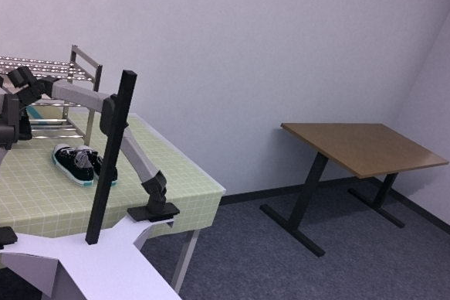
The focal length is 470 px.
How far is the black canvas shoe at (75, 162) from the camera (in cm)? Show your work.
Real size: about 11.5 cm
Endpoints: (65, 174), (86, 152)
Size in pixels = sqrt((86 - 65)^2 + (174 - 152)^2) = 30 px
Depth = focal length * real size / size in pixels = 470 * 11.5 / 30 = 180.2 cm
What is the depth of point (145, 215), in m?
1.73
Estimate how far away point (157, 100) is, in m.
2.69
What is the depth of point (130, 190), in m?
1.89
